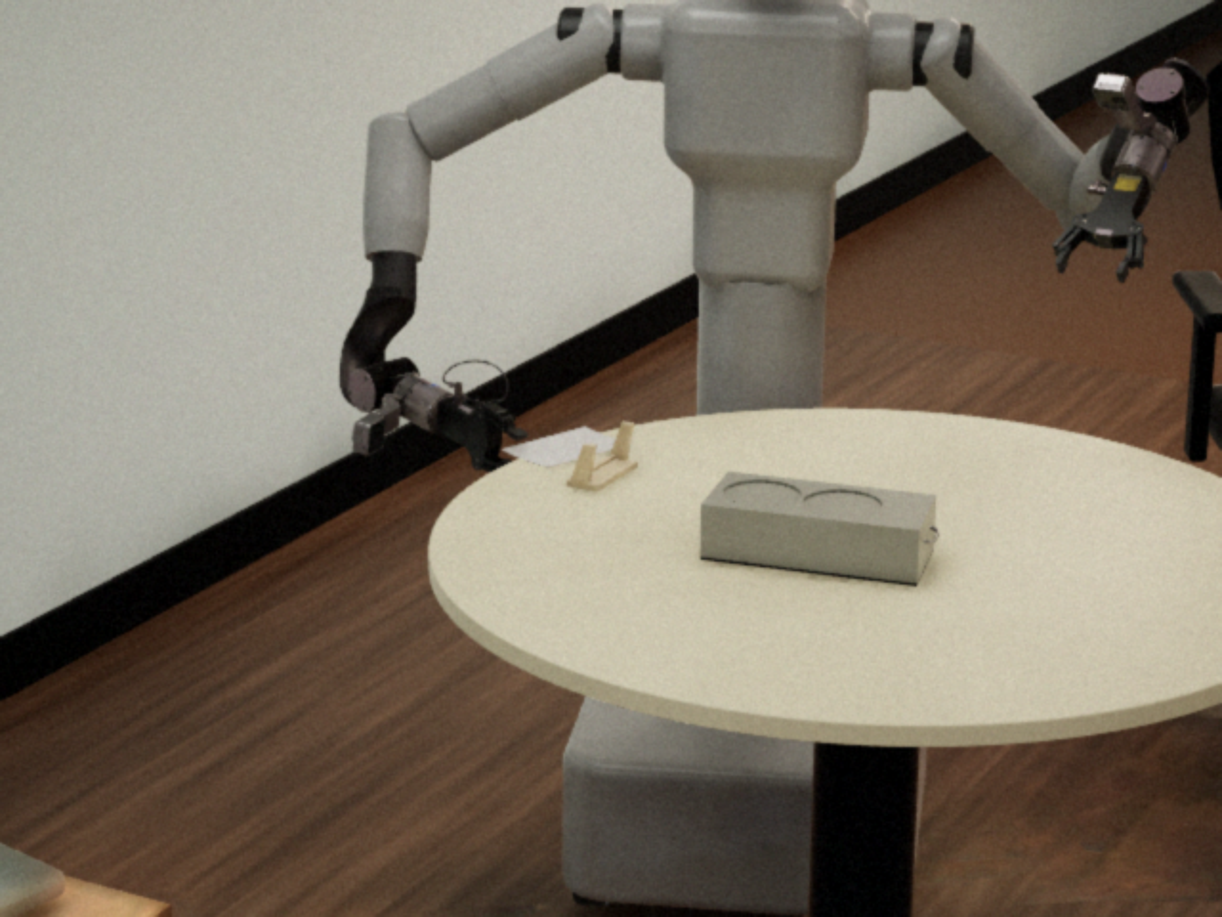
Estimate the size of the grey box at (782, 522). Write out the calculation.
Real size ≈ 26.4 cm
Opposite edges: (700, 513), (935, 541)
Apparent size = sqrt((935 - 700)^2 + (541 - 513)^2) = 237 px
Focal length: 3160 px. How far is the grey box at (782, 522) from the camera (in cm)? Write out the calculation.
Depth = focal length * real size / apparent size = 3160 * 26.4 / 237 = 352.0 cm
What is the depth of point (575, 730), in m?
4.339
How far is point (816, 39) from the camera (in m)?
4.003
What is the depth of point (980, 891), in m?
4.464
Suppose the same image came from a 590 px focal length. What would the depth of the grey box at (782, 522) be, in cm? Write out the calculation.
Depth = focal length * real size / apparent size = 590 * 26.4 / 237 = 65.7 cm
